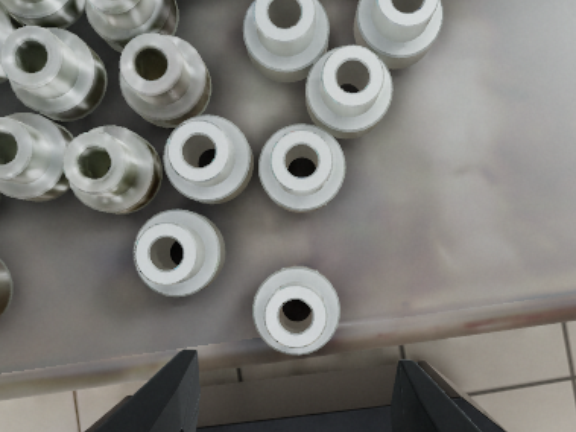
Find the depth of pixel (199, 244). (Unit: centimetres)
17.5 centimetres

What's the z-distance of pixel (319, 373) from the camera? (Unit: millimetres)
868 millimetres

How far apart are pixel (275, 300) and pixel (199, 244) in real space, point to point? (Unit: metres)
0.031 metres

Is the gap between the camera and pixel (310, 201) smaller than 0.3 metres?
Yes

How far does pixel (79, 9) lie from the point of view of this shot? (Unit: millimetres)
199 millimetres

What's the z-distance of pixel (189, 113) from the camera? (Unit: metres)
0.188 metres

